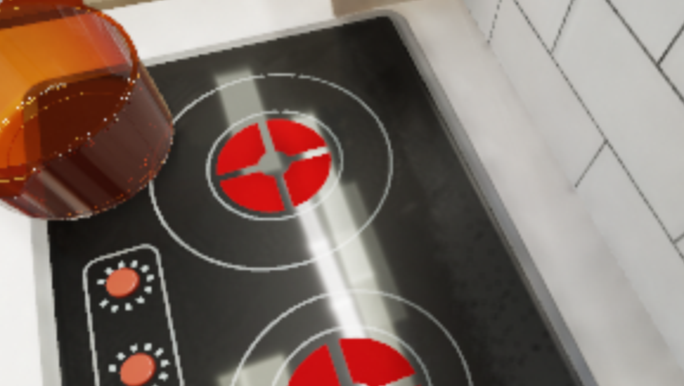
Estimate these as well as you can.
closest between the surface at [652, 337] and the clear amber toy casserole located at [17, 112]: The surface at [652, 337]
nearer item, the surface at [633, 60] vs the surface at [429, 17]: The surface at [633, 60]
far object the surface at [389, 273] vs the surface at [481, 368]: The surface at [389, 273]
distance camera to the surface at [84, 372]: 0.17 m
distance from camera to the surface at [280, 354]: 0.17 m
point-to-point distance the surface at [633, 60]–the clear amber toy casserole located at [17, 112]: 0.26 m
